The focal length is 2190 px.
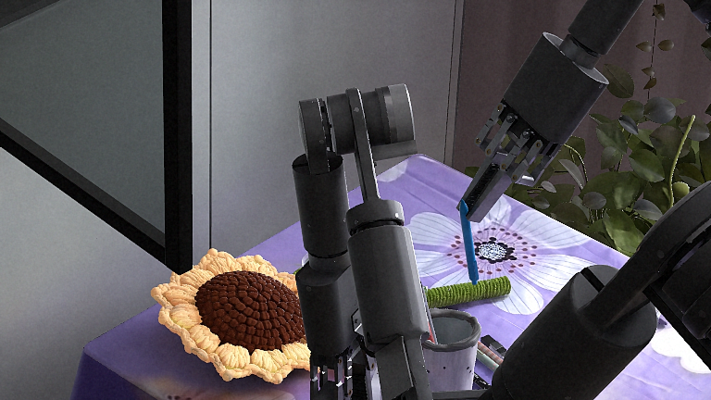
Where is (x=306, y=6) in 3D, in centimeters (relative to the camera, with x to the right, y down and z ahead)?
(-6.6, -26.1, 295.3)

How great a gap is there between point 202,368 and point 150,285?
437 millimetres

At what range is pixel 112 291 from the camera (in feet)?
9.400

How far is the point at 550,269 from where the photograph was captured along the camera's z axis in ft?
8.841

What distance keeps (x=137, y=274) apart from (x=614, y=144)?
0.659 m

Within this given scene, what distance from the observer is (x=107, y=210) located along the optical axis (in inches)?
83.91

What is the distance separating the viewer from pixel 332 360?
6.877ft

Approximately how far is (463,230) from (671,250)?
703 millimetres

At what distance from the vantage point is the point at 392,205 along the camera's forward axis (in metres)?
1.974

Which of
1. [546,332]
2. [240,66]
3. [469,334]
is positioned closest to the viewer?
[546,332]

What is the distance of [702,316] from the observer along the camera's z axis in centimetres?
163.4

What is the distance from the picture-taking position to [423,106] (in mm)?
3283

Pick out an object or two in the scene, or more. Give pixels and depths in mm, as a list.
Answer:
- blue pen (463, 208): 2307 mm

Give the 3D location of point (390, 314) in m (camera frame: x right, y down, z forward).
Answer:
(0.031, 0.101, 1.932)

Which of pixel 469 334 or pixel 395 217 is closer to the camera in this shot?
pixel 395 217

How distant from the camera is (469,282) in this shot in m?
2.624

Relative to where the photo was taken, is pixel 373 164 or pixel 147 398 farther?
pixel 147 398
